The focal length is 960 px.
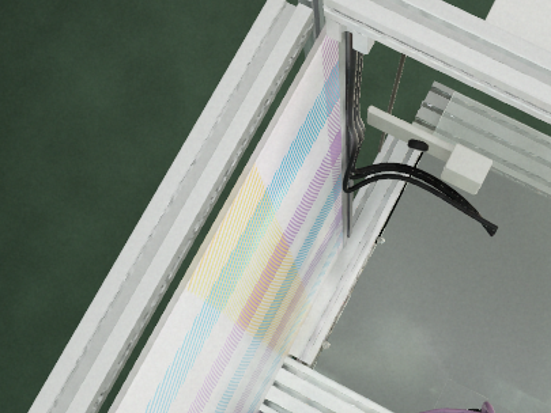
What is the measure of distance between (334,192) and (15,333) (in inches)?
57.37

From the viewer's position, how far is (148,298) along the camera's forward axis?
0.58 metres

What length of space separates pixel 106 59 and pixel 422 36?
198.2 centimetres

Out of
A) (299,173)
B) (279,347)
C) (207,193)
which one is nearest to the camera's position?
(207,193)

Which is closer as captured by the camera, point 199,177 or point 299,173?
point 199,177

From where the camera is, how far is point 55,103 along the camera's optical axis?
242.4cm

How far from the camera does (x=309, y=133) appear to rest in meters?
0.73

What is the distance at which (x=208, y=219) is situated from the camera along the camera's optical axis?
2.34 m

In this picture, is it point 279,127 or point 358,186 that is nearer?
point 279,127

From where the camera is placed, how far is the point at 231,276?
2.333ft

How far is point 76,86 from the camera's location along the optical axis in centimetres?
243.0

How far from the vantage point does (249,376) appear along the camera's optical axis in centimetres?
114.9

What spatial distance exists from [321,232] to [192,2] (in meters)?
1.45

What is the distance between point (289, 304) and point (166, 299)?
116.1 cm

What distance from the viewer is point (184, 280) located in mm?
591

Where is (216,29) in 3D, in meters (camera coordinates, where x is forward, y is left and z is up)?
(2.434, 0.148, 0.448)

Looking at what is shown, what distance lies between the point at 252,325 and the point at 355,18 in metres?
0.46

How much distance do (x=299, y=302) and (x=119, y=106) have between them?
4.097 ft

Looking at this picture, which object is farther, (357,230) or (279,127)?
(357,230)

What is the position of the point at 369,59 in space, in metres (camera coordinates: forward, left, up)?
(2.388, -0.234, 0.369)

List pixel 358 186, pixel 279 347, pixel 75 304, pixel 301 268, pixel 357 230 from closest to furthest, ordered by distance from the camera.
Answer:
pixel 358 186
pixel 301 268
pixel 279 347
pixel 357 230
pixel 75 304

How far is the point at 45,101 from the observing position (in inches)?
95.58

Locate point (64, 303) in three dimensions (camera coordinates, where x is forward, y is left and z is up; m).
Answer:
(2.322, 0.489, -0.225)
